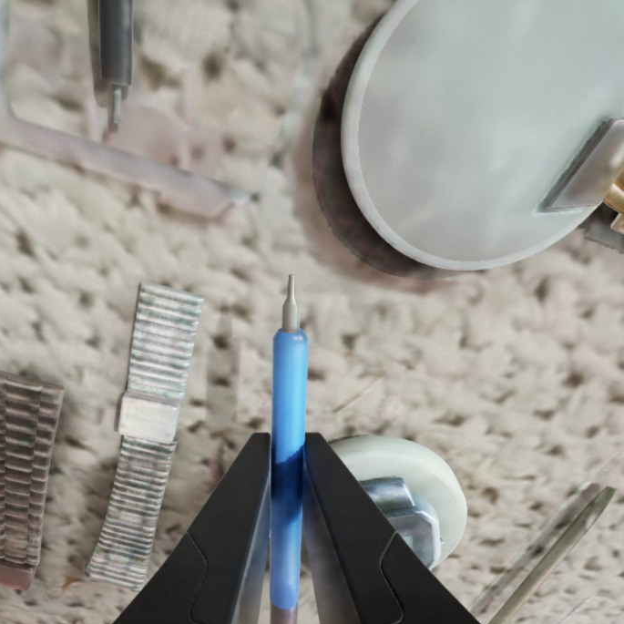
(1) In the wrist view, how should the gripper be shifted to sit in line with the silver watch band at <178, 311>? Tell me briefly.
Solution: Correction is 2.5cm to the left and 2.7cm up.
(2) what's the forward distance to the tapered silver watch band at <14, 427> from the fingertips along the approach axis
Tell me briefly.
Solution: Around 1.9cm to go.
(3) The tapered silver watch band at <14, 427>, relative to the gripper: left side or right side? Tell me briefly.
Solution: Should be left.
(4) How far should the end effector advance along its axis to be level with the silver watch band at <178, 311>? Tell me briefly.
Solution: 2.0cm or so.
